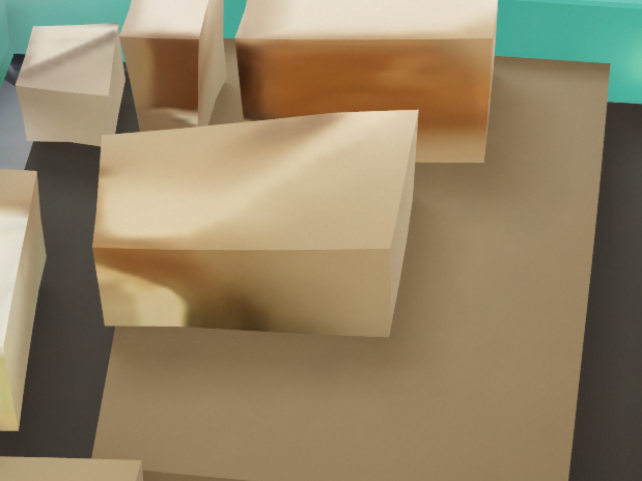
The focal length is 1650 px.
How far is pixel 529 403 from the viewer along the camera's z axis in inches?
20.84

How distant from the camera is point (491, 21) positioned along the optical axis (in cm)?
61.2

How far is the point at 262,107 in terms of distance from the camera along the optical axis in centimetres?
62.4

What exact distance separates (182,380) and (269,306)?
0.124 ft

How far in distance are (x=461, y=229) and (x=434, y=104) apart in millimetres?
52

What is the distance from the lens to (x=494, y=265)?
0.58 metres

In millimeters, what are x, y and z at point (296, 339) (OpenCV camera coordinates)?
(-8, 33, 556)

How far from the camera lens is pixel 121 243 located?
21.17 inches

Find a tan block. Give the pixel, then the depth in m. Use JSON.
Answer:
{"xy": [252, 194], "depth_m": 0.557}

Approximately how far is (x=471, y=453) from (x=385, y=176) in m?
0.10

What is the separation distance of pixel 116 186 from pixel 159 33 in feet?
0.24

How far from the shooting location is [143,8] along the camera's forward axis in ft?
2.04

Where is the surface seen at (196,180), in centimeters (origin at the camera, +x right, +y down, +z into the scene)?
(-4.2, -2.0, 56.4)

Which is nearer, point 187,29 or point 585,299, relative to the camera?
point 585,299

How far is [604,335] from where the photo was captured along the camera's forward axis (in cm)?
59.5

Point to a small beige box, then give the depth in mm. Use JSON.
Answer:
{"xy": [80, 94], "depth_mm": 659}

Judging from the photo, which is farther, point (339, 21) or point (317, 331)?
point (339, 21)

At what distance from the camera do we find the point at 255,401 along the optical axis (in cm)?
53.3

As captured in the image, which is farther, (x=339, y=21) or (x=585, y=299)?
(x=339, y=21)
